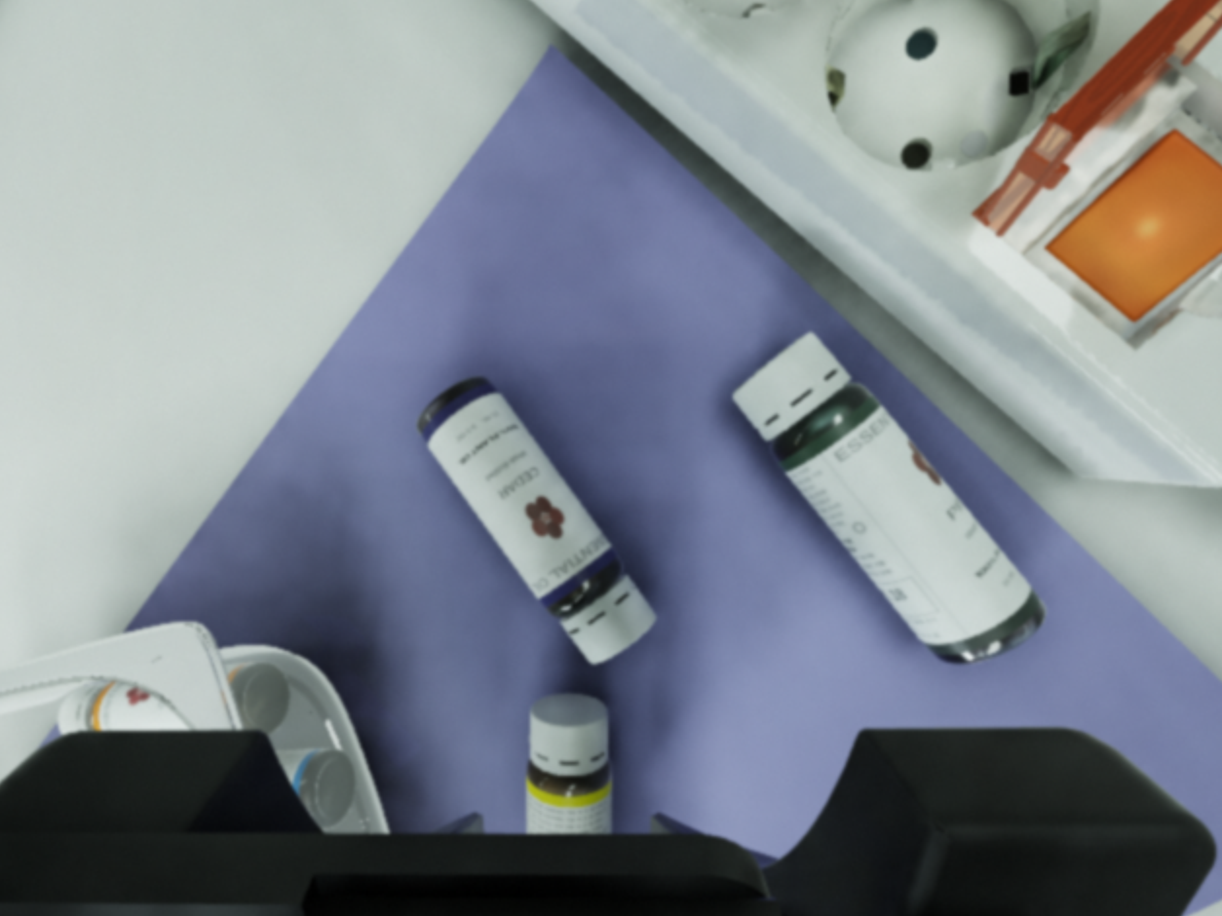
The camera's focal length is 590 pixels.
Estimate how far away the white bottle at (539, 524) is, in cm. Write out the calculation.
True span ≈ 6.3 cm
Edge pixels: (443, 392), (594, 600)
Apparent span = √((594 − 443)² + (600 − 392)²) = 257 px
Depth = focal length × true span ÷ apparent span = 590 × 6.3 ÷ 257 = 14.5 cm
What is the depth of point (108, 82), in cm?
18.5
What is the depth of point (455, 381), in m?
0.168
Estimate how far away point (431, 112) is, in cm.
16.0
